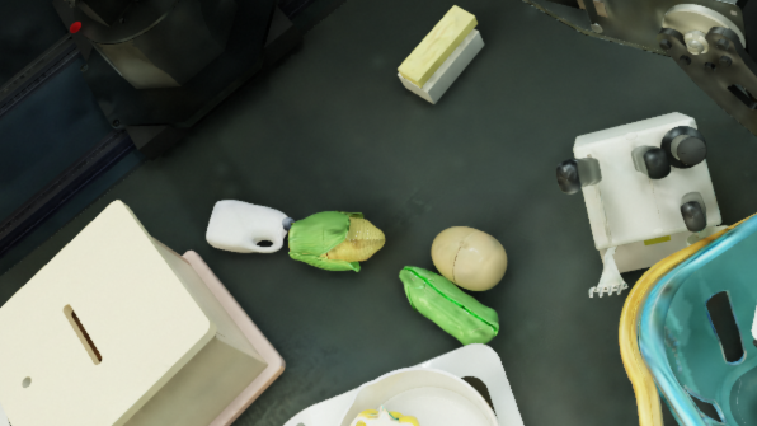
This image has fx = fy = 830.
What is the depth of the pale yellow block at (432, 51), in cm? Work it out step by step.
Physical size: about 7.7 cm
Edges: (407, 80), (467, 12)
Apparent size = sqrt((467 - 407)^2 + (80 - 12)^2) = 91 px
Depth = focal length * physical size / apparent size = 830 * 7.7 / 91 = 70.2 cm
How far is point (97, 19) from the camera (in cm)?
73.3
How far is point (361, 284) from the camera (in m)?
0.656
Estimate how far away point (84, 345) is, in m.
0.584
